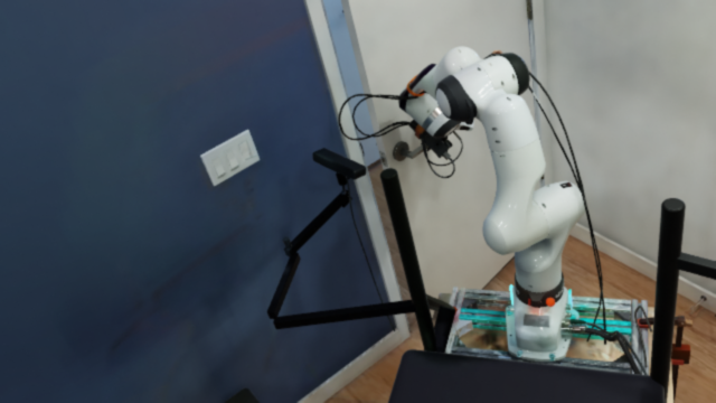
In terms of distance to the camera, which is greater: the surface at 281,250 or the surface at 517,69? the surface at 281,250
Which is further off, the surface at 21,338 or the surface at 611,163? the surface at 611,163
Please tell me the depth of the surface at 608,95 as seen from the camera. ~2.45 metres
Determine the distance from the surface at 289,339 to the surface at 611,163. ~1.40 metres
How far off is the surface at 608,95 from the surface at 398,129? ~0.84 metres
Please tell me the depth of the surface at 289,339 as seen from the camera. ~2.41 metres
